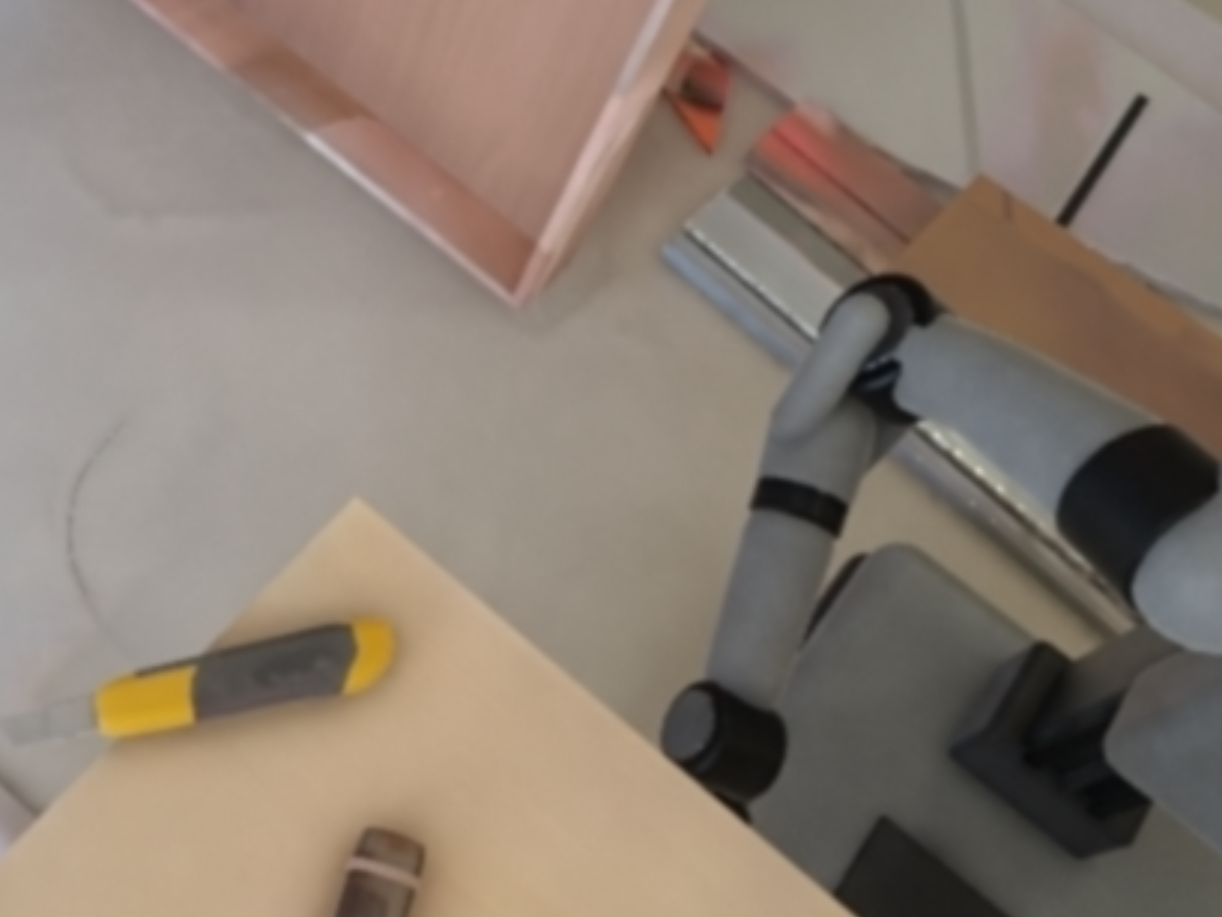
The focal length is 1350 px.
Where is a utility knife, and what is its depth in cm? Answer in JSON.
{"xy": [240, 679], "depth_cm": 60.9}
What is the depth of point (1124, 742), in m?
0.937
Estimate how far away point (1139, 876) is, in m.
1.284
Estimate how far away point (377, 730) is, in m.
0.630
